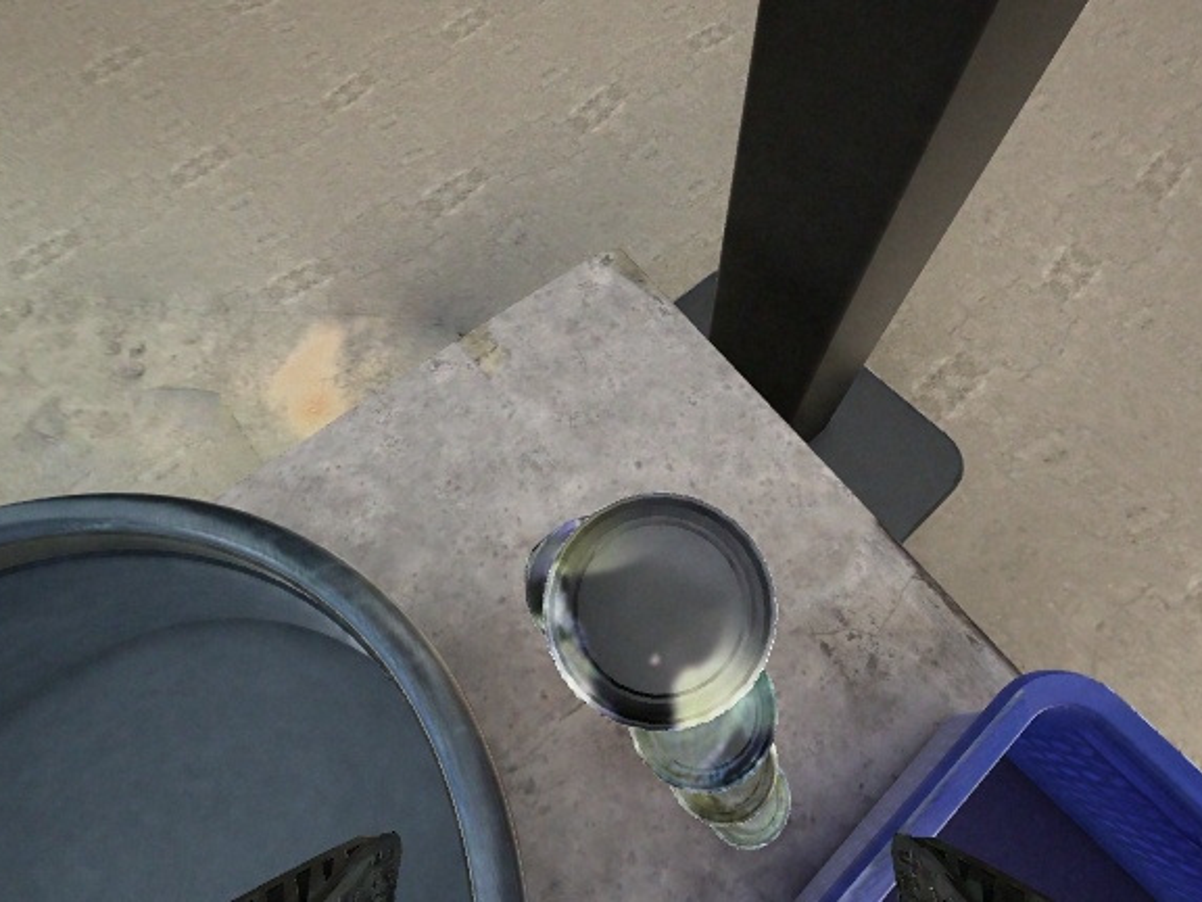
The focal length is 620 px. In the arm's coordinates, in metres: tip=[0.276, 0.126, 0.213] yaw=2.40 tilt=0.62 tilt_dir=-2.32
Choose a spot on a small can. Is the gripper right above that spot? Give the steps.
Small can: at (627, 577)
Going straight down, the gripper lands at: (647, 751)
Offset right in the image ≈ -0.005 m
Offset up in the image ≈ 0.041 m
Image right, in the arm's axes = (cos(yaw), sin(yaw)) = (cos(2.40), sin(2.40)) = (-0.737, 0.675)
Image up, in the arm's axes = (-sin(yaw), cos(yaw)) = (-0.675, -0.737)
Move = offset right × image right + offset up × image up = -0.005 × (-0.737, 0.675) + 0.041 × (-0.675, -0.737) = (-0.024, -0.034) m
Goal = tip + move = (0.276, 0.126) + (-0.024, -0.034) = (0.252, 0.092) m
Distance to move = √((-0.024)² + (-0.034)²) = 0.042 m
Lined up (within 0.02 m)? 0.042 ≥ 0.02, so no
